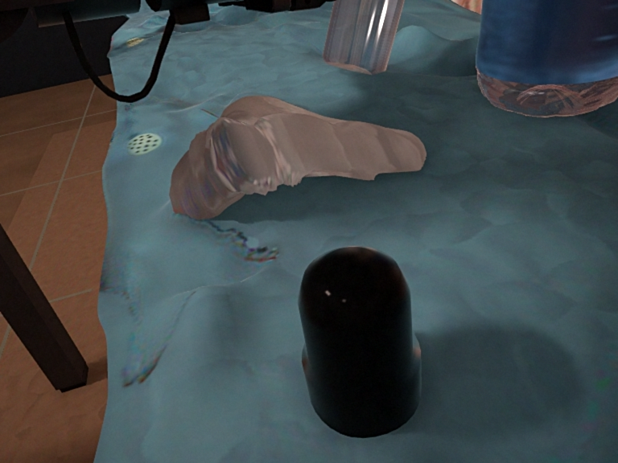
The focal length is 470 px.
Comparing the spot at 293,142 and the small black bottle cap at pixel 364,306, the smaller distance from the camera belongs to the small black bottle cap at pixel 364,306.
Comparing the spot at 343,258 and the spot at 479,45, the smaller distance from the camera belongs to the spot at 343,258.
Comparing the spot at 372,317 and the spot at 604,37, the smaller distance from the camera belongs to the spot at 372,317.
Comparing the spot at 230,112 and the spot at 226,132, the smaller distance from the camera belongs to the spot at 226,132.
